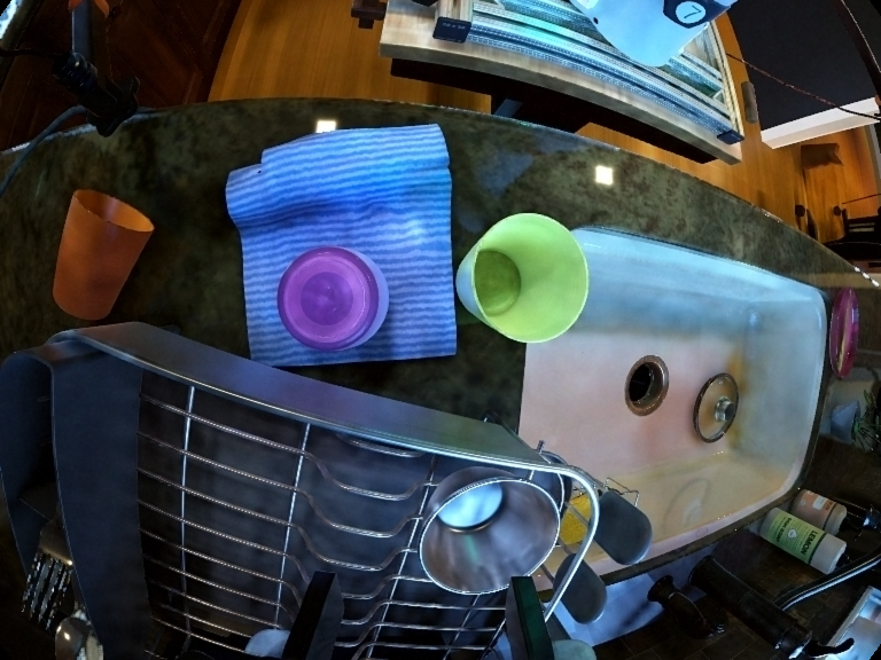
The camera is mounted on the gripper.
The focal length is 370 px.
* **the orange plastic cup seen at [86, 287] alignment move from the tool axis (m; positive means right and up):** (-0.246, +0.104)
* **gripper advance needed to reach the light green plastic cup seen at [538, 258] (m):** 0.177
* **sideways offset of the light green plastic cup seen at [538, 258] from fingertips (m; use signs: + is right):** +0.077
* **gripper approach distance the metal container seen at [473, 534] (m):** 0.128
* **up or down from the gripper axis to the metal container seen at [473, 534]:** down
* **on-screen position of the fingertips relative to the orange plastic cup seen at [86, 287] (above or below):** below
